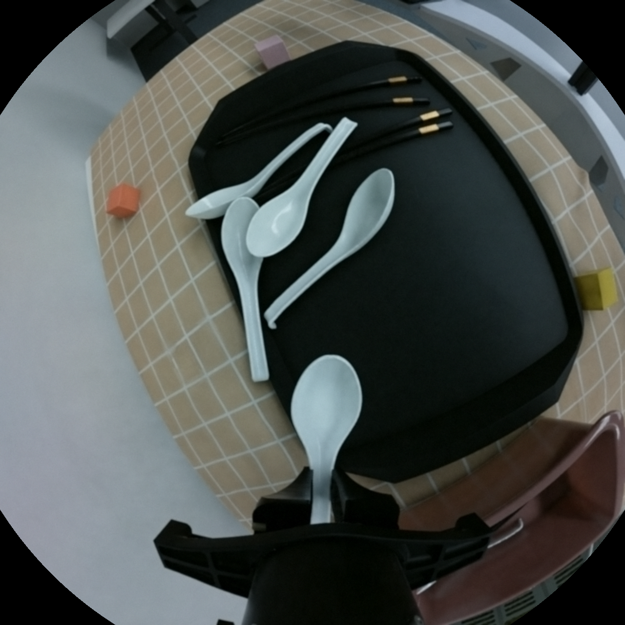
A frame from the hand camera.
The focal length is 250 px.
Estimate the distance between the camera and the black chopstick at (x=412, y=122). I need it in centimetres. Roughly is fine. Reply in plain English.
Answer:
Its depth is about 18 centimetres.
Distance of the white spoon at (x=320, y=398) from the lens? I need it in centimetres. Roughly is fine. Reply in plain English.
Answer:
Maybe 15 centimetres.
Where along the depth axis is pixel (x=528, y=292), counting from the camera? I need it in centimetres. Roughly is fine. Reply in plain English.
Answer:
That's 17 centimetres.
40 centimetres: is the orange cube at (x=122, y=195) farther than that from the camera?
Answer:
No.
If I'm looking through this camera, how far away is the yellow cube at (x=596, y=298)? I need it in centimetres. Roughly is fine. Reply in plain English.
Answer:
Approximately 13 centimetres.
